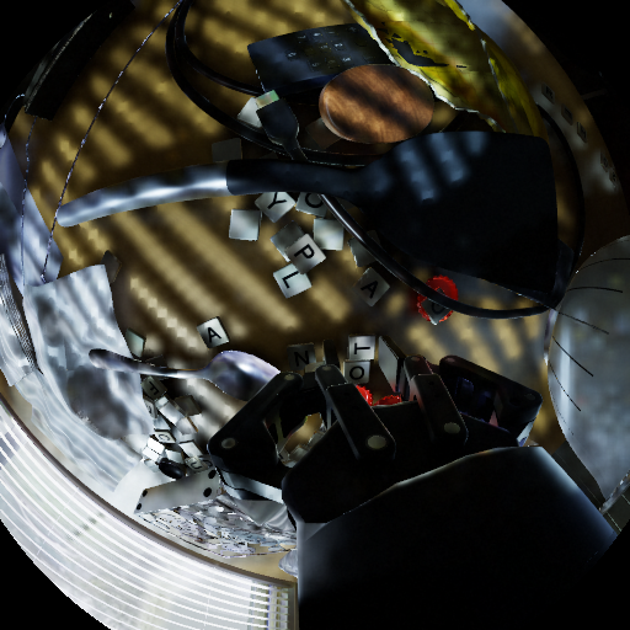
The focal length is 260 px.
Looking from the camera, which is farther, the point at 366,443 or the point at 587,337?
the point at 587,337

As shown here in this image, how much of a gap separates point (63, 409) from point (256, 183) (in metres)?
0.322

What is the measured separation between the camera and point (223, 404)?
18.8 cm

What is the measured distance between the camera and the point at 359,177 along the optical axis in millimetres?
127

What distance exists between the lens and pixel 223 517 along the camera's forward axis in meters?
0.177

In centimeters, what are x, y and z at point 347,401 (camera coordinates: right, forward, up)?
(1.2, 8.9, -3.1)

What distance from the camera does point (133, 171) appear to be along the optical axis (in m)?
0.131

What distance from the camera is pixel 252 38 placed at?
0.343ft

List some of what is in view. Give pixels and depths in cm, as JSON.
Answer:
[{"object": "black spatula", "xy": [452, 214], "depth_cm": 12.0}, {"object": "yellow bag", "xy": [481, 81], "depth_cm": 10.1}, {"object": "black cable", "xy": [268, 103], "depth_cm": 10.8}, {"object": "metal spoon", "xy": [246, 369], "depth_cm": 17.6}]

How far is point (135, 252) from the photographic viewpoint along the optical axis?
150 millimetres

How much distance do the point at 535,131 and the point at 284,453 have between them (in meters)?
0.324

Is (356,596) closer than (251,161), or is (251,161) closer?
(356,596)

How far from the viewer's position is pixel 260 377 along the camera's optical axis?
6.85 inches

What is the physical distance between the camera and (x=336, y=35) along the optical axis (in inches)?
3.58

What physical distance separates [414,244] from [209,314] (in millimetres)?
136

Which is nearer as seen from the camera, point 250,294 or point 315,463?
point 315,463

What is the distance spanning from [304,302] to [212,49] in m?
0.205

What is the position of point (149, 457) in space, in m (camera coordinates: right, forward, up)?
(-0.175, 0.205, -0.150)
